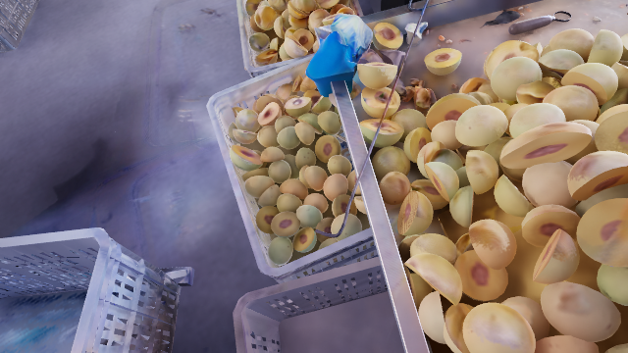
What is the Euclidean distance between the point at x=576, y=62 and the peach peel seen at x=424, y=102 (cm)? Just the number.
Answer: 22.3
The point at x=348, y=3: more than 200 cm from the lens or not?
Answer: nope
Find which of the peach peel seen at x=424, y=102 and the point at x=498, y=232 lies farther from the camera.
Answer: peach peel seen at x=424, y=102
